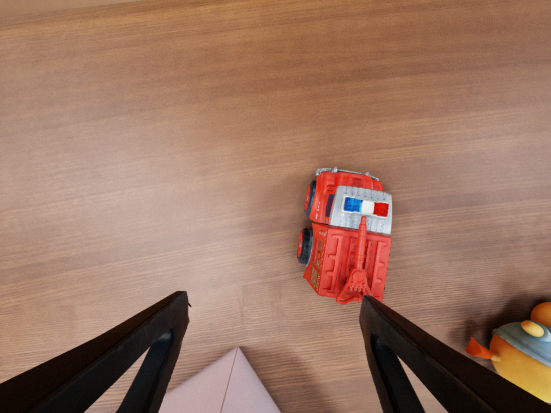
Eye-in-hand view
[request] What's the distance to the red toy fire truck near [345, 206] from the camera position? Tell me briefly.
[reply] Close to 13.5 cm.
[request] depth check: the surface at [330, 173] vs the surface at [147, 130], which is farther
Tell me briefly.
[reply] The surface at [147, 130] is further away.
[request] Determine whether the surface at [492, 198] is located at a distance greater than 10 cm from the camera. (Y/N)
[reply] Y.
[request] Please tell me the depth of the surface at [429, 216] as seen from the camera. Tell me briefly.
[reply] Looks like 20.8 cm.
